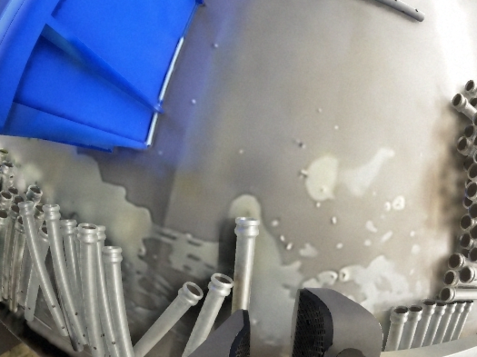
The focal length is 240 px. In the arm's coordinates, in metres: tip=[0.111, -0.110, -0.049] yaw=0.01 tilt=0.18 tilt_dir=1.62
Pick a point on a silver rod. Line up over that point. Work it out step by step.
Silver rod: at (240, 292)
Where the gripper would land: (265, 279)
Error right in the image ~ -0.016 m
Error up in the image ~ -0.004 m
Image right, in the arm's axes = (cos(yaw), sin(yaw)) = (cos(0.01), sin(0.01)) = (1.000, 0.010)
Image up, in the arm's axes = (-sin(yaw), cos(yaw)) = (-0.010, 1.000)
Move = error right * image right + error up * image up = -0.016 * (1.000, 0.010) + (-0.004) * (-0.010, 1.000) = (-0.016, -0.004) m
New position = tip + move = (0.111, -0.110) + (-0.016, -0.004) = (0.095, -0.114) m
Distance to move = sqrt((-0.016)**2 + (-0.004)**2) = 0.016 m
Already lined up (within 0.02 m)? 0.016 < 0.02, so yes
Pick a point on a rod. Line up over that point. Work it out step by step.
Rod: at (472, 256)
Where the gripper would land: (265, 279)
Error right in the image ~ 0.184 m
Error up in the image ~ -0.007 m, after correcting for the viewing angle (in raw pixels, the point is above the landing spot)
Image right, in the arm's axes = (cos(yaw), sin(yaw)) = (cos(0.01), sin(0.01)) = (1.000, 0.010)
Image up, in the arm's axes = (-sin(yaw), cos(yaw)) = (-0.010, 1.000)
Move = error right * image right + error up * image up = 0.184 * (1.000, 0.010) + (-0.007) * (-0.010, 1.000) = (0.184, -0.005) m
New position = tip + move = (0.111, -0.110) + (0.184, -0.005) = (0.295, -0.115) m
Distance to move = sqrt(0.184**2 + (-0.005)**2) = 0.184 m
Already lined up (within 0.02 m)? 0.184 >= 0.02, so no
